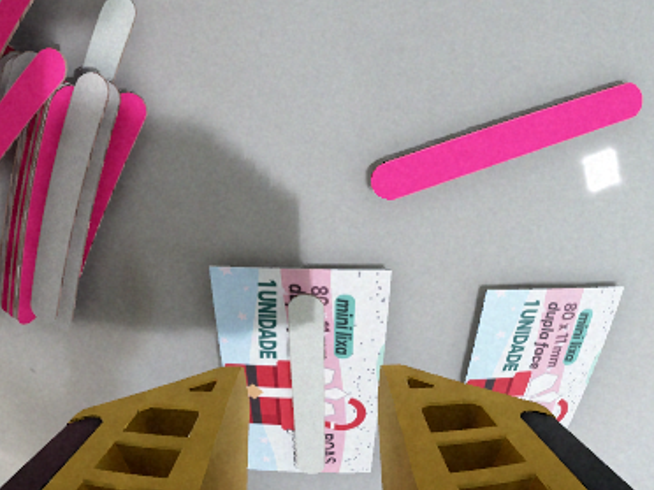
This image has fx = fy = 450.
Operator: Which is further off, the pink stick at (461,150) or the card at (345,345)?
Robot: the card
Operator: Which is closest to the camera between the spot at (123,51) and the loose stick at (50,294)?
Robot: the spot at (123,51)
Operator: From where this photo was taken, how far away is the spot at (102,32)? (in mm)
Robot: about 95 mm
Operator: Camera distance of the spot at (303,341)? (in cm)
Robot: about 13.0 cm
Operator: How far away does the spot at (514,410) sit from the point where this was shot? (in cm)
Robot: about 6.7 cm
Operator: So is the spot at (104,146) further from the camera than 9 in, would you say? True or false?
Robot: false
